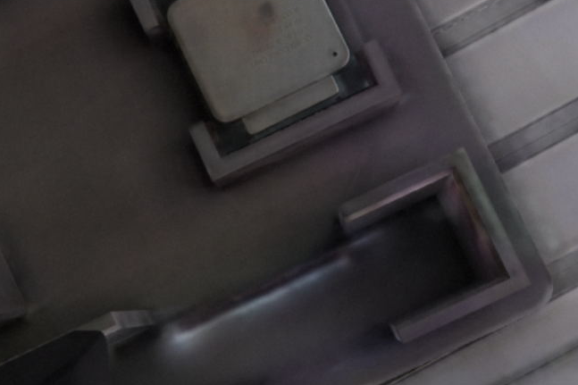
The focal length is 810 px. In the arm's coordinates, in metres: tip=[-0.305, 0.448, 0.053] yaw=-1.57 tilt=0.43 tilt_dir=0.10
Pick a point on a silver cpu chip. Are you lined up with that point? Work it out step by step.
Silver cpu chip: pixel (291, 63)
Going straight down, the gripper lands at: (371, 334)
Error right in the picture: about -0.022 m
Error up in the picture: about 0.075 m
Picture right, in the arm's axes = (cos(yaw), sin(yaw)) = (cos(-1.57), sin(-1.57)) = (0.001, -1.000)
Picture up, in the arm's axes = (-sin(yaw), cos(yaw)) = (1.000, 0.001)
Move = error right * picture right + error up * picture up = -0.022 * (0.001, -1.000) + 0.075 * (1.000, 0.001) = (0.075, 0.022) m
Goal = tip + move = (-0.305, 0.448) + (0.075, 0.022) = (-0.230, 0.470) m
Distance to move = sqrt(0.075^2 + 0.022^2) = 0.078 m
Lined up (within 0.02 m)? 0.078 >= 0.02, so no
